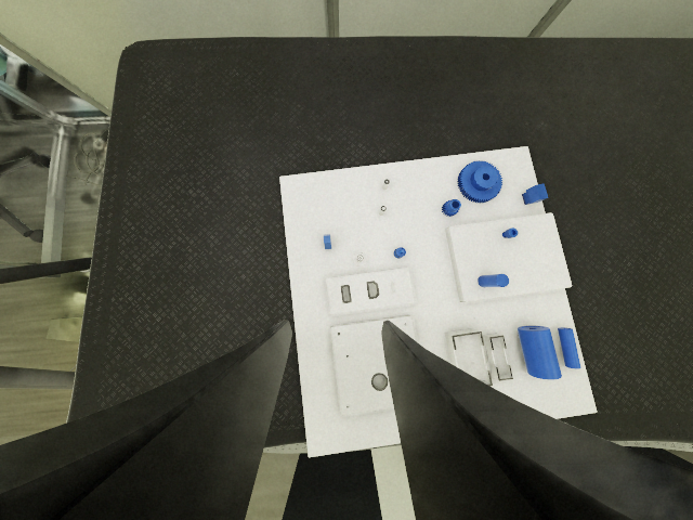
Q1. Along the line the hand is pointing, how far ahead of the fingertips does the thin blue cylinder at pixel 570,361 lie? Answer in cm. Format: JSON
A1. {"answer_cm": 6.8}

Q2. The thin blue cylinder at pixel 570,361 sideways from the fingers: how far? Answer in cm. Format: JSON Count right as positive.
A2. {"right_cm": 29.7}

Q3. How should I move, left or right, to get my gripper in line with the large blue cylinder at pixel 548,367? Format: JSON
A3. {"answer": "right"}

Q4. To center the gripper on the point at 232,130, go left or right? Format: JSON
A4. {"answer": "left"}

